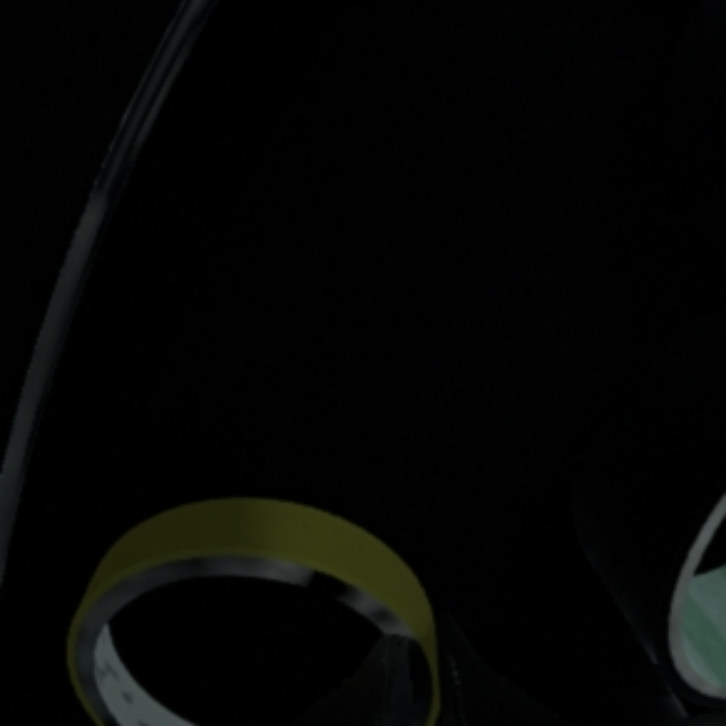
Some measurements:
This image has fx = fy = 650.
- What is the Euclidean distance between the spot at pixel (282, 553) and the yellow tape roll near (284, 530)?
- 0.7 centimetres
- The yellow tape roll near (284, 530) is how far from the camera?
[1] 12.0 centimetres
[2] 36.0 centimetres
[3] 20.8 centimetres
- 1
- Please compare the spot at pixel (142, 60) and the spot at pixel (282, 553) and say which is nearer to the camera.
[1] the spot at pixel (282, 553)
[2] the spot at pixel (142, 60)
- 2
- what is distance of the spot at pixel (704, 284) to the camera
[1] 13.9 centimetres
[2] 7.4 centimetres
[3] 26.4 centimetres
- 1
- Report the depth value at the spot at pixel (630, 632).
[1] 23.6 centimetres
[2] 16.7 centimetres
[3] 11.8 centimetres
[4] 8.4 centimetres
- 2
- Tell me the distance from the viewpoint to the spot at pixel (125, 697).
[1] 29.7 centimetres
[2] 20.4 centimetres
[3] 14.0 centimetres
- 3
